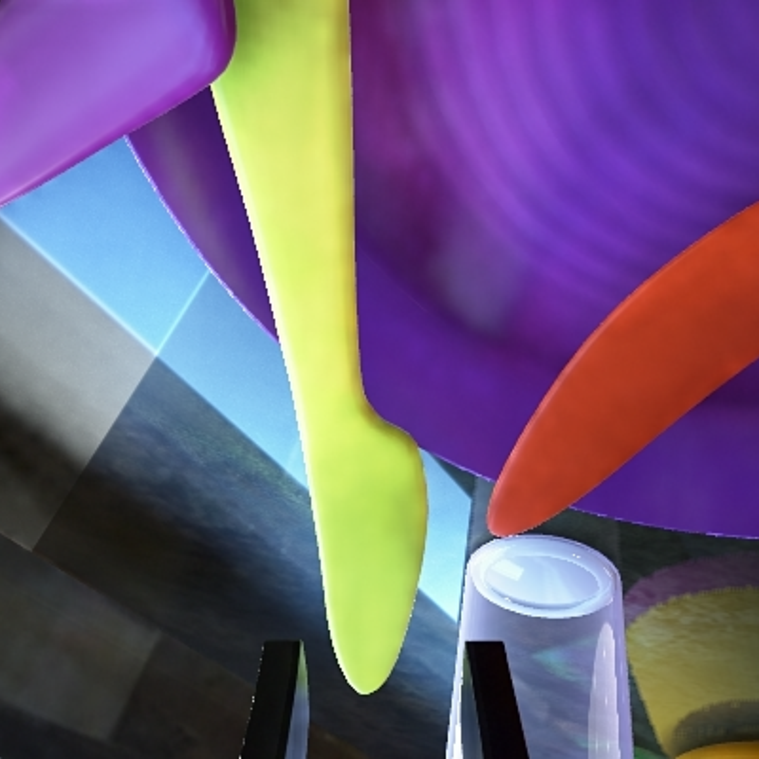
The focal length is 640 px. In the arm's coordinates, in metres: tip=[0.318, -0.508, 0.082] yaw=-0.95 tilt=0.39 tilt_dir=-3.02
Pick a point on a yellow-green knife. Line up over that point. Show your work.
Yellow-green knife: at (270, 88)
Where the gripper would land: (403, 578)
Error right in the picture: about -0.024 m
Error up in the picture: about 0.091 m
Picture right, in the arm's axes = (cos(yaw), sin(yaw)) = (cos(-0.95), sin(-0.95)) = (0.582, -0.813)
Picture up, in the arm's axes = (-sin(yaw), cos(yaw)) = (0.813, 0.582)
Move = error right * picture right + error up * picture up = -0.024 * (0.582, -0.813) + 0.091 * (0.813, 0.582) = (0.060, 0.072) m
New position = tip + move = (0.318, -0.508) + (0.060, 0.072) = (0.378, -0.436) m
Length of the move = sqrt(0.060^2 + 0.072^2) = 0.094 m
Lined up already (within 0.02 m)? 0.094 >= 0.02, so no
